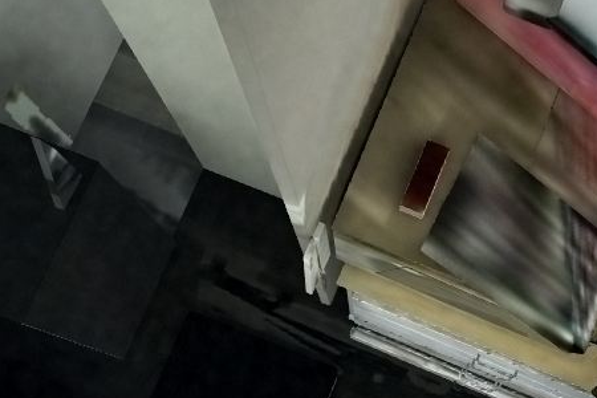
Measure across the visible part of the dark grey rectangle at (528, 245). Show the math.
Actual span ≈ 25.7 cm
Edges: (490, 300), (562, 199)
Apparent span = sqrt((562 - 490)^2 + (300 - 199)^2) = 124 px
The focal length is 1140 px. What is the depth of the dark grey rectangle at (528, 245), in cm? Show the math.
Distance from the camera = focal length * actual span / apparent span = 1140 * 25.7 / 124 = 236.3 cm
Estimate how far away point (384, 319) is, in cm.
277.8
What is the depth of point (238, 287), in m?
3.446
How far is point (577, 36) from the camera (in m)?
2.110
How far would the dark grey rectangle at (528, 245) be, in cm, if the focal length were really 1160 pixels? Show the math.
Distance from the camera = focal length * actual span / apparent span = 1160 * 25.7 / 124 = 240.4 cm
